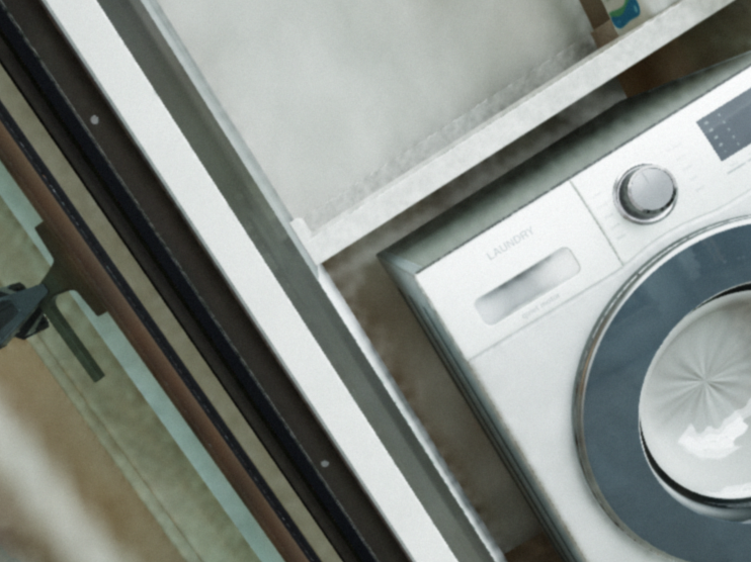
Does the width of the washer soap drawer exceed 10 centimetres? Answer yes or no.
Yes

How long is the washer soap drawer from one end to the other? Roughly is fine. Don't use digits.
Twenty-three centimetres

What's the distance between the washer soap drawer at (494, 294) and the washer programme knob at (656, 191)? Roughly is fine. Don't use digits.
Twenty-three centimetres

If I'm looking through this camera, how far away is the washer soap drawer? Roughly is fine. Don't use digits.
Ninety-one centimetres

